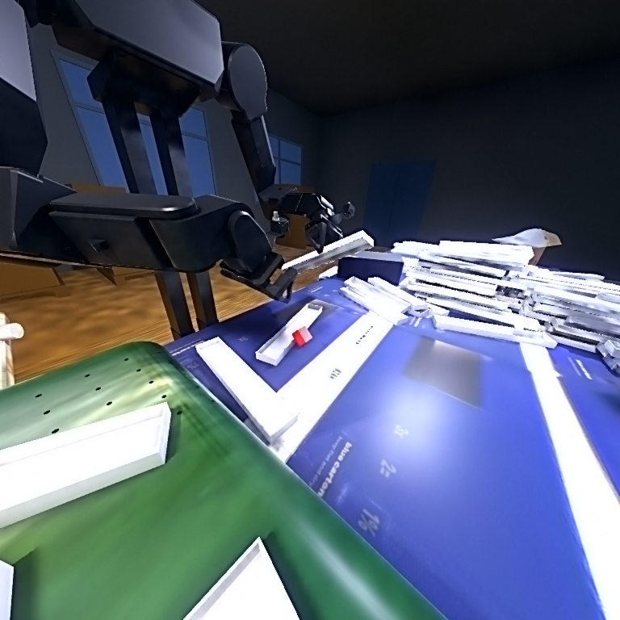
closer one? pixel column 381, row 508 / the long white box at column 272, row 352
Pixel column 381, row 508

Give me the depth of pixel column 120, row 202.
21.5 cm

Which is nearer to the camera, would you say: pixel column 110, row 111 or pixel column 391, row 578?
Pixel column 391, row 578

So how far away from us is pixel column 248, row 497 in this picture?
16.4 cm

